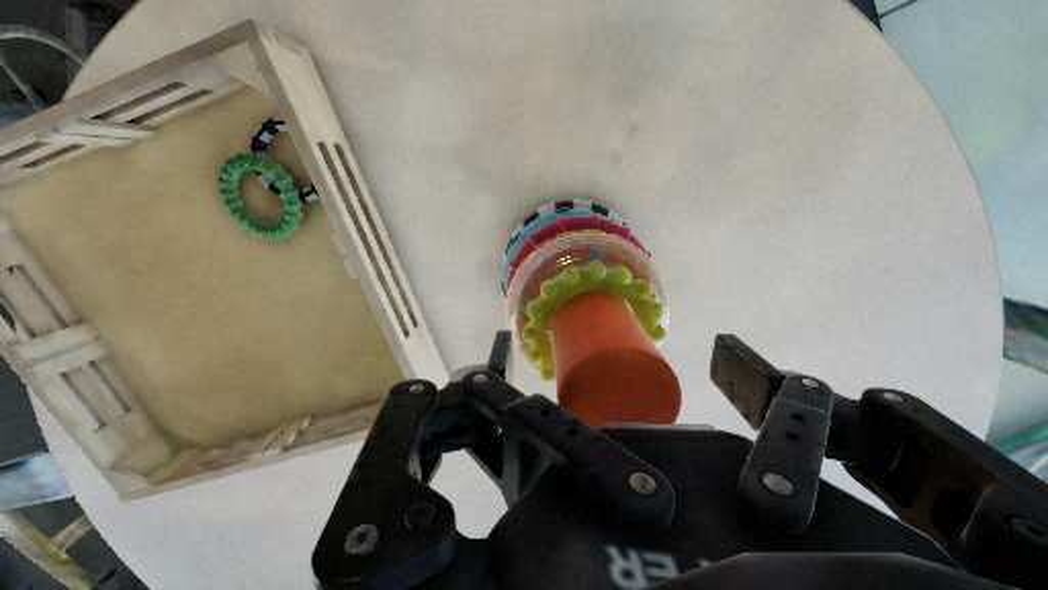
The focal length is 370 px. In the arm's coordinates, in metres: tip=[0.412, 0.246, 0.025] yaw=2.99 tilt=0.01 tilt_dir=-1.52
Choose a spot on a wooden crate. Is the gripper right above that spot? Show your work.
Wooden crate: pixel (158, 328)
Going straight down, the gripper lands at: (579, 275)
Gap right in the image ≈ -0.368 m
Gap up in the image ≈ -0.057 m
Image right, in the arm's axes = (cos(yaw), sin(yaw)) = (cos(2.99), sin(2.99)) = (-0.989, 0.151)
Image up, in the arm's axes = (-sin(yaw), cos(yaw)) = (-0.151, -0.989)
Move = gap right * image right + gap up * image up = -0.368 * (-0.989, 0.151) + (-0.057) * (-0.151, -0.989) = (0.373, 0.001) m
Target = tip + move = (0.412, 0.246) + (0.373, 0.001) = (0.785, 0.247) m
Length of the move = sqrt(0.373^2 + 0.001^2) = 0.373 m
Lined up (within 0.02 m)? 0.373 >= 0.02, so no
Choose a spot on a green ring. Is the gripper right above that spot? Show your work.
Green ring: pixel (291, 224)
Going straight down, the gripper lands at: (579, 275)
Gap right in the image ≈ -0.219 m
Gap up in the image ≈ 0.037 m
Image right, in the arm's axes = (cos(yaw), sin(yaw)) = (cos(2.99), sin(2.99)) = (-0.989, 0.151)
Image up, in the arm's axes = (-sin(yaw), cos(yaw)) = (-0.151, -0.989)
Move = gap right * image right + gap up * image up = -0.219 * (-0.989, 0.151) + 0.037 * (-0.151, -0.989) = (0.211, -0.070) m
Target = tip + move = (0.412, 0.246) + (0.211, -0.070) = (0.623, 0.176) m
Length of the move = sqrt(0.211^2 + (-0.070)^2) = 0.222 m
Lined up (within 0.02 m)? 0.222 >= 0.02, so no
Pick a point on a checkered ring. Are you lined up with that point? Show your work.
Checkered ring: pixel (258, 146)
Going straight down, the gripper lands at: (579, 275)
Gap right in the image ≈ -0.236 m
Gap up in the image ≈ 0.092 m
Image right, in the arm's axes = (cos(yaw), sin(yaw)) = (cos(2.99), sin(2.99)) = (-0.989, 0.151)
Image up, in the arm's axes = (-sin(yaw), cos(yaw)) = (-0.151, -0.989)
Move = gap right * image right + gap up * image up = -0.236 * (-0.989, 0.151) + 0.092 * (-0.151, -0.989) = (0.220, -0.127) m
Target = tip + move = (0.412, 0.246) + (0.220, -0.127) = (0.632, 0.119) m
Length of the move = sqrt(0.220^2 + (-0.127)^2) = 0.254 m
Lined up (within 0.02 m)? 0.254 >= 0.02, so no
